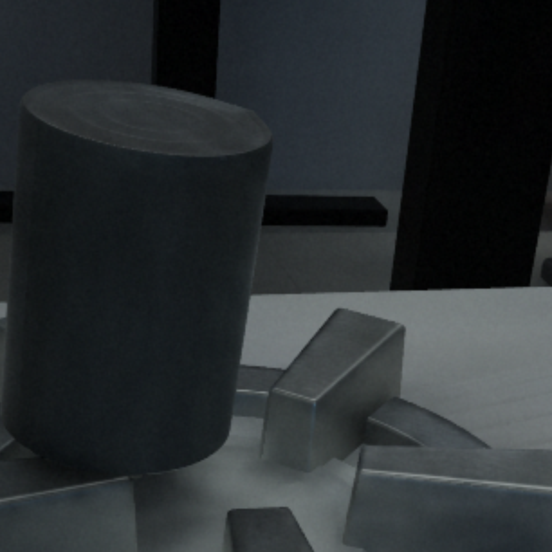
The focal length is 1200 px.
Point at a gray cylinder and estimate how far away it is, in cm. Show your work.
Pixel: (141, 296)
Opposite edges: (107, 474), (150, 85)
Size in the image = sqrt((150 - 107)^2 + (474 - 85)^2) = 391 px
True size ≈ 7.2 cm
Depth = focal length * true size / size in the image = 1200 * 7.2 / 391 = 22.1 cm
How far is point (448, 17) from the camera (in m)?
0.70
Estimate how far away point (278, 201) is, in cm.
179.6
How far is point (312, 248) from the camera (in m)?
1.71
